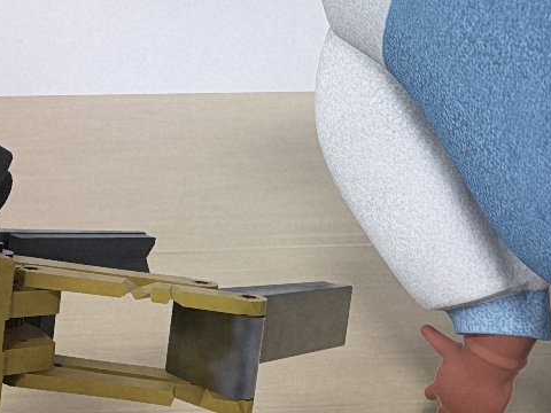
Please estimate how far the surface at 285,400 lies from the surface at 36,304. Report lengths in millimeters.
256
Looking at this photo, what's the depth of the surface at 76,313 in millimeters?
536
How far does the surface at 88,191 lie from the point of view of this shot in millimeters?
719
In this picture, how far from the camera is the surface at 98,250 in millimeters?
345
